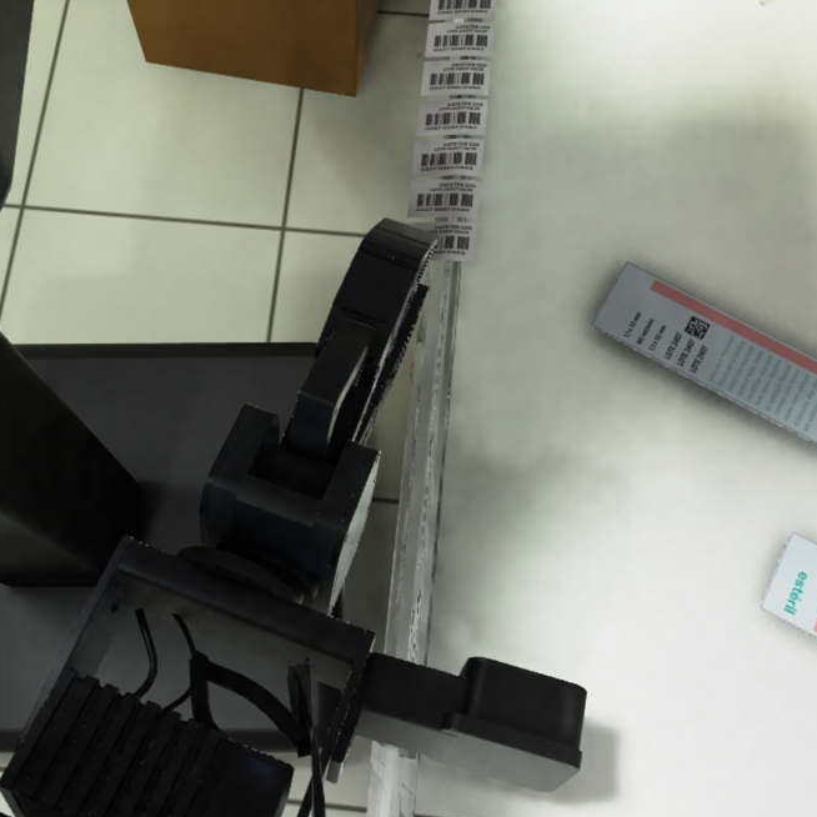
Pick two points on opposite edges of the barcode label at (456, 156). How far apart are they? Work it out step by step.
Real size ≈ 3.3 cm
Edges: (413, 158), (482, 156)
Size in pixels = √((482 − 413)² + (158 − 156)²) = 69 px
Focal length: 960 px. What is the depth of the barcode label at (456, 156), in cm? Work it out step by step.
Depth = focal length × real size / size in pixels = 960 × 3.3 / 69 = 45.9 cm
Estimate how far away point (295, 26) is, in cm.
159.9
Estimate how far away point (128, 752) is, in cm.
30.7
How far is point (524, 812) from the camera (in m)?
0.38
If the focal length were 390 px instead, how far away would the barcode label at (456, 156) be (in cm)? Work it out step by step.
Depth = focal length × real size / size in pixels = 390 × 3.3 / 69 = 18.7 cm
